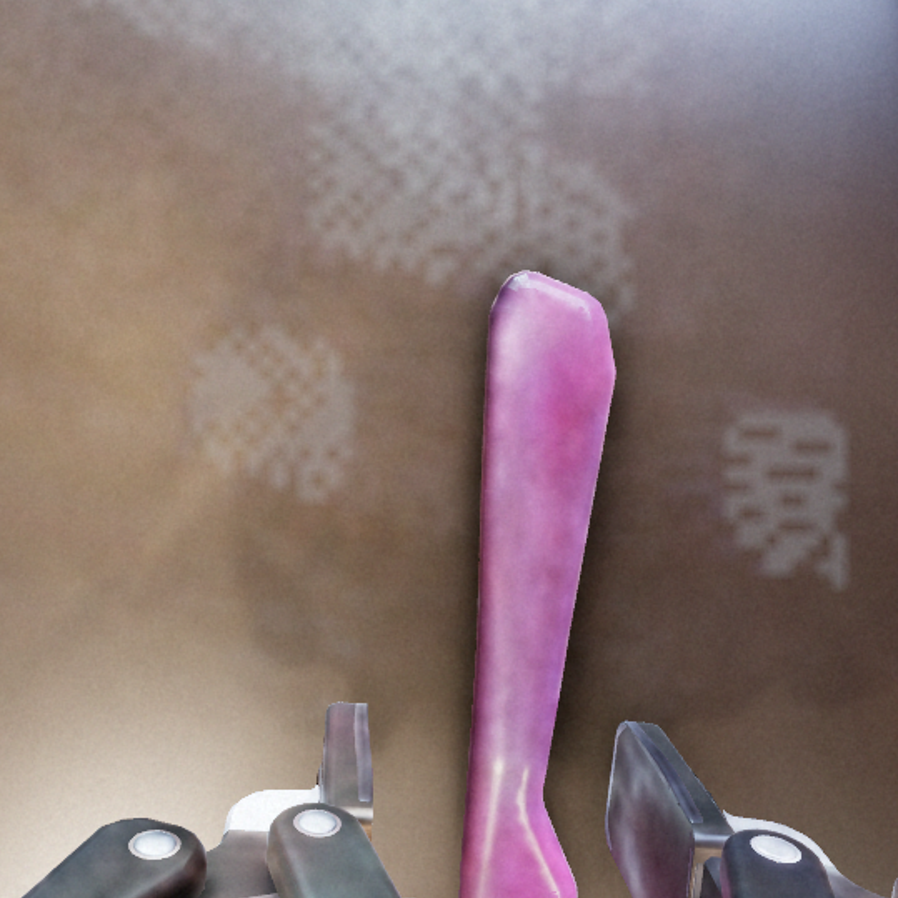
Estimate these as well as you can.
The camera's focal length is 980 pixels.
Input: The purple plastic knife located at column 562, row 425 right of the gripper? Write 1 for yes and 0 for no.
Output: 1
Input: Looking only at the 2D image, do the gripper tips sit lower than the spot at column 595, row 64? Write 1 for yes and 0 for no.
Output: 1
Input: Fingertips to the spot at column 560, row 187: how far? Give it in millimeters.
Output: about 104 mm
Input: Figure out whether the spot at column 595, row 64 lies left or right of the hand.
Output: right
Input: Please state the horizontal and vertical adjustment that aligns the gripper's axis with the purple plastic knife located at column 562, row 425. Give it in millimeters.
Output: right by 14 mm, up by 55 mm
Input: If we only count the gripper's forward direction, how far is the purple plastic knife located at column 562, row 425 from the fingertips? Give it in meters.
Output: about 0.014 m
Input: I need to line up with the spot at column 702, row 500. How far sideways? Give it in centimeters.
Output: right by 4.2 cm
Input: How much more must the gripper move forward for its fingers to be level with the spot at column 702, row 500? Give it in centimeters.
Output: about 2.0 cm
